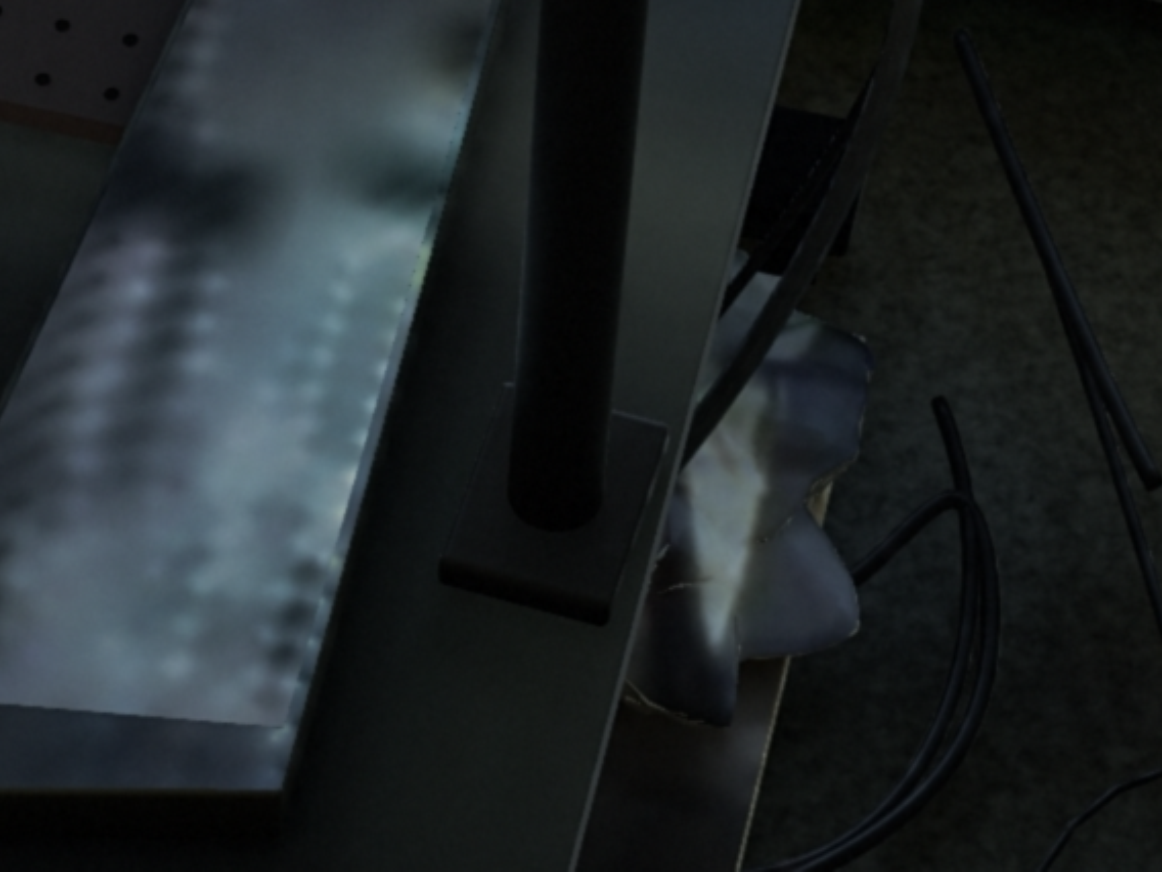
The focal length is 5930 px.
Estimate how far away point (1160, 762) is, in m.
2.830
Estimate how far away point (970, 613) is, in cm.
276.9
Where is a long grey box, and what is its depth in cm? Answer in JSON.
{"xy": [127, 531], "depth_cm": 198.1}
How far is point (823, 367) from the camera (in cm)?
279.0
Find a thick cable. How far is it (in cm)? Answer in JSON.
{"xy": [723, 391], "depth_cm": 246.5}
